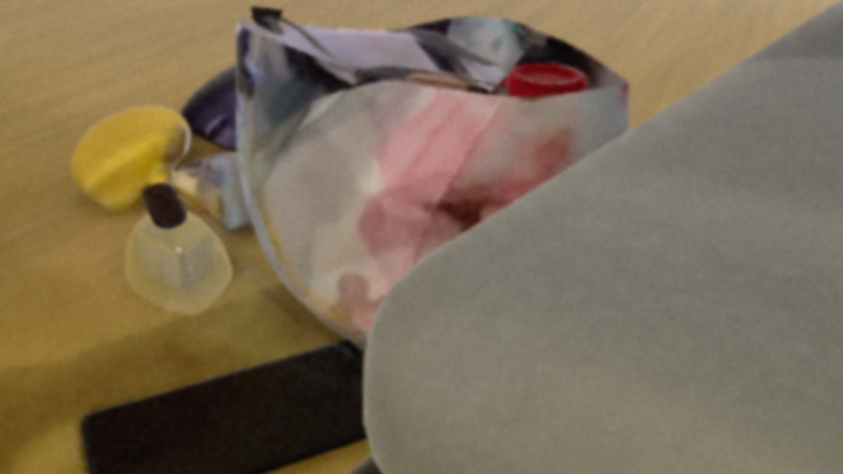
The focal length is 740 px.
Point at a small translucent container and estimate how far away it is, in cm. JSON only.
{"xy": [187, 253], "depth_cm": 49.0}
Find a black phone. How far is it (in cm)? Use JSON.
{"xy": [257, 429], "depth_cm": 39.4}
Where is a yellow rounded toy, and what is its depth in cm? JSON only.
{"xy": [142, 146], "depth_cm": 63.2}
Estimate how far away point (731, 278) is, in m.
0.170
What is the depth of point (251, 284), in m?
0.532
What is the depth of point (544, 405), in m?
0.156
